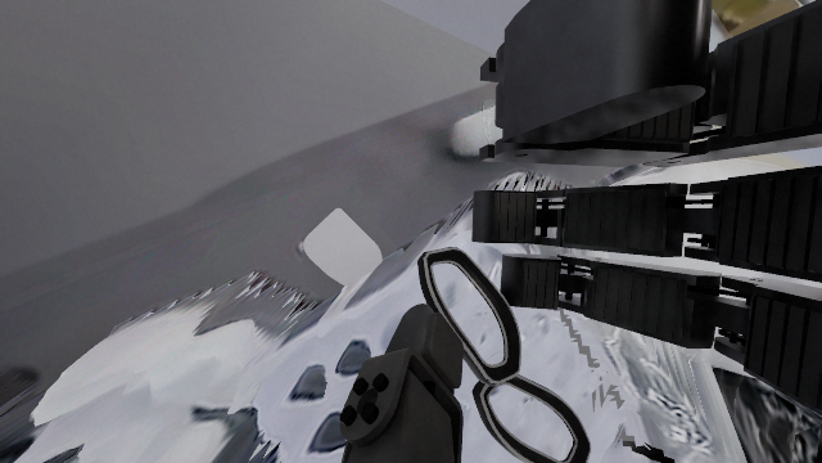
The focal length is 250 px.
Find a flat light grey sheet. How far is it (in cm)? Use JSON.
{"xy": [353, 252], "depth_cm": 15.4}
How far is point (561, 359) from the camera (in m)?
0.141
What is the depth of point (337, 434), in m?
0.110
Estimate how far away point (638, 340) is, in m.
0.132
